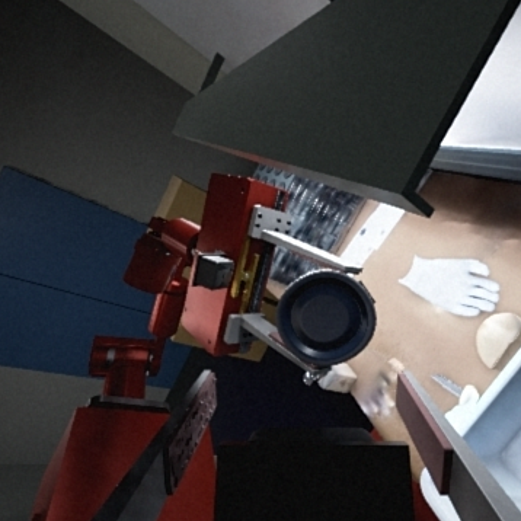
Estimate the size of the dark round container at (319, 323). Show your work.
Actual span ≈ 6.8 cm
Edges: (285, 345), (368, 290)
Apparent span = sqrt((368 - 285)^2 + (345 - 290)^2) = 100 px
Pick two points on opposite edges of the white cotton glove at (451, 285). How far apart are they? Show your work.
Actual span ≈ 20.1 cm
Edges: (398, 282), (499, 289)
Apparent span = sqrt((499 - 398)^2 + (289 - 282)^2) = 101 px
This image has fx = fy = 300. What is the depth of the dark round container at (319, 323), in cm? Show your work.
Distance from the camera = focal length * actual span / apparent span = 300 * 6.8 / 100 = 20.4 cm
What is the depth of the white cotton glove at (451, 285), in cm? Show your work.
Distance from the camera = focal length * actual span / apparent span = 300 * 20.1 / 101 = 59.7 cm
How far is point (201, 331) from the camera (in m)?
0.297
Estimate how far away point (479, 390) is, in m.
0.500
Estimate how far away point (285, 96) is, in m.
0.176
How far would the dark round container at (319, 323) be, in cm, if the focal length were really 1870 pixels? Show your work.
Distance from the camera = focal length * actual span / apparent span = 1870 * 6.8 / 100 = 127.2 cm
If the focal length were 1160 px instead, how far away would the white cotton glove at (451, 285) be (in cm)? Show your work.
Distance from the camera = focal length * actual span / apparent span = 1160 * 20.1 / 101 = 230.9 cm
